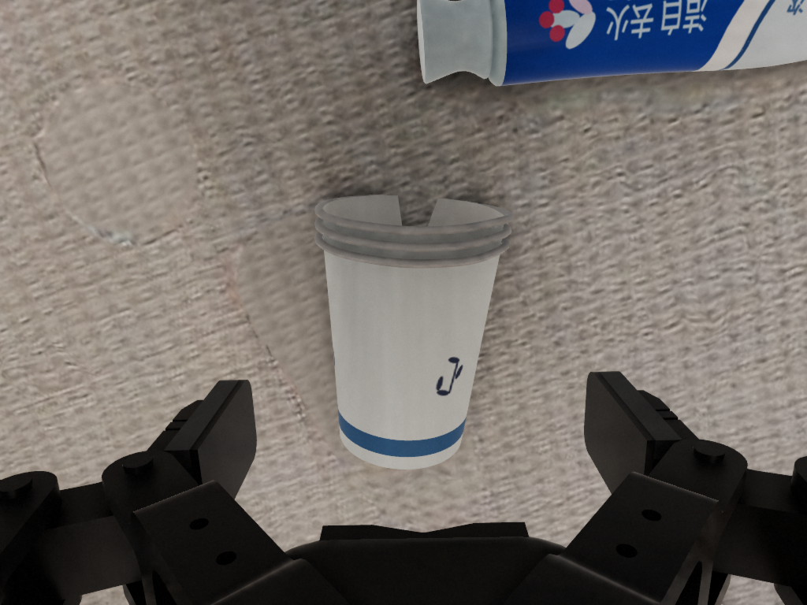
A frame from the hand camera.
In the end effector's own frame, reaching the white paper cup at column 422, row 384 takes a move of 0.2 cm to the right, 1.9 cm down and 5.3 cm forward.
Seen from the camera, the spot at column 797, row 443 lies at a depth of 28.1 cm.
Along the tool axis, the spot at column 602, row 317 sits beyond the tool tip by 11.3 cm.
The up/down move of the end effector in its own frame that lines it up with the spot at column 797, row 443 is 7.6 cm down.
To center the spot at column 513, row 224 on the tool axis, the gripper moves 4.3 cm to the right and 3.1 cm up.
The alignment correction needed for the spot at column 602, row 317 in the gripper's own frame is 8.7 cm to the right and 1.2 cm down.
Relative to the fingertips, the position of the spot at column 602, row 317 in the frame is higher.
